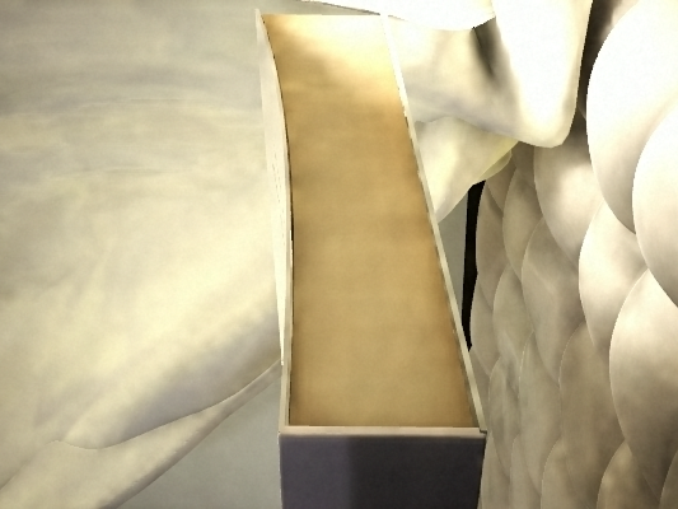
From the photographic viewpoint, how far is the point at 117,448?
0.402 metres

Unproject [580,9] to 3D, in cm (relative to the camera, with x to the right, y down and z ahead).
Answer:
(7.8, -7.9, 27.7)

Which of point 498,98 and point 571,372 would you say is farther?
point 571,372

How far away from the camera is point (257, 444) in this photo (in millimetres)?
719

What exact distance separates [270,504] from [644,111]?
0.599 m

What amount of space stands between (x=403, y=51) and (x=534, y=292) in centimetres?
14.8

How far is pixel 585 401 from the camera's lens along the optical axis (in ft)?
1.028

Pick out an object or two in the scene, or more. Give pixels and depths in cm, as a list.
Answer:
- long narrow box (420,407): 7.9 cm

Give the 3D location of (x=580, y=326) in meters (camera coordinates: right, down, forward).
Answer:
(0.095, 0.028, 0.337)

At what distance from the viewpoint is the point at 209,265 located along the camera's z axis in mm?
364

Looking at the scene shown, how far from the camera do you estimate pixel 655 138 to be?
0.218 m

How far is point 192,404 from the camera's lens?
1.245 feet

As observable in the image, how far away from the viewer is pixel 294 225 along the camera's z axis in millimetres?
108

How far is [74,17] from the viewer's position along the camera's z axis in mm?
297

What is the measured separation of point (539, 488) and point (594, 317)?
163mm

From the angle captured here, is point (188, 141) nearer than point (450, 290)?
No

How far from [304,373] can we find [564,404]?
287 mm

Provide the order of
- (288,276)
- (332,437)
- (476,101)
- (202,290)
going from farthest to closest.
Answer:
(202,290) > (476,101) > (288,276) > (332,437)
